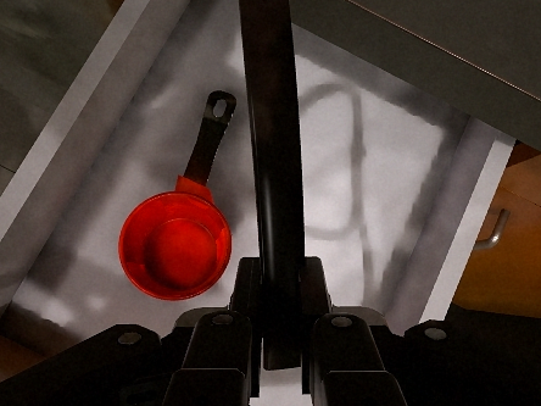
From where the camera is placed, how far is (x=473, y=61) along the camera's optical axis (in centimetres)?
21.5

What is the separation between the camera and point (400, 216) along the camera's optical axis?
32.7cm

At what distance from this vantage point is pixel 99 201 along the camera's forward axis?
0.31 m

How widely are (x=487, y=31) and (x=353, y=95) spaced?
0.414 feet

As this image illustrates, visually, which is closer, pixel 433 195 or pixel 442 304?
pixel 442 304

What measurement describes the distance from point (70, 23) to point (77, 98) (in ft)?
0.60

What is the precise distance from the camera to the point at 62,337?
29.6cm

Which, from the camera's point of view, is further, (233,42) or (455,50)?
(233,42)

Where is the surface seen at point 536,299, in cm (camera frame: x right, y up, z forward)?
(35.4, -12.8, 63.4)

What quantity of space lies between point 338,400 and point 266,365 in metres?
0.07

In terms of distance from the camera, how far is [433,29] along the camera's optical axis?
0.708 feet

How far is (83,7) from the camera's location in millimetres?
360

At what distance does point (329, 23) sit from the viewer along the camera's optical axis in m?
0.24

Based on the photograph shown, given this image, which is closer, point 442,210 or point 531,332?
point 442,210

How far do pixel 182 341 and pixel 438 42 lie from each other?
179 mm

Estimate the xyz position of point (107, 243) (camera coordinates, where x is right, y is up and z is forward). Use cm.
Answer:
(-10.3, -2.5, 30.7)

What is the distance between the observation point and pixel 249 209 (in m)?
0.32

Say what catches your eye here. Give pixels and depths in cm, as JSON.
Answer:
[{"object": "red utensil", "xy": [182, 235], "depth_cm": 30.6}]
